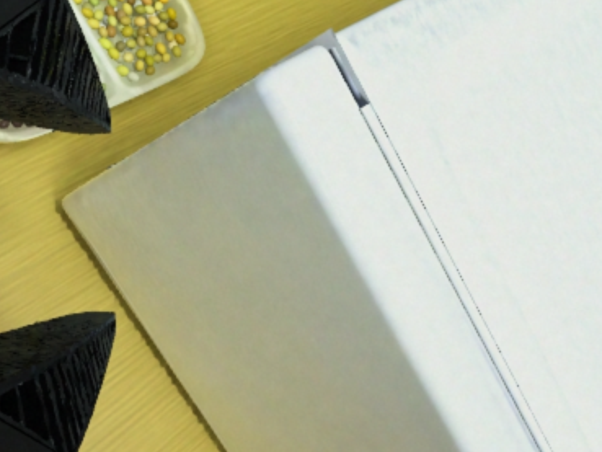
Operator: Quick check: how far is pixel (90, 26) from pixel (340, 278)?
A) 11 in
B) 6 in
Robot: A
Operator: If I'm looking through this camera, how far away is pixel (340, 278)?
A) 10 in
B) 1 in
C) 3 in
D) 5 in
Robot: A
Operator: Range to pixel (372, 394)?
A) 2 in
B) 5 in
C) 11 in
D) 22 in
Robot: C
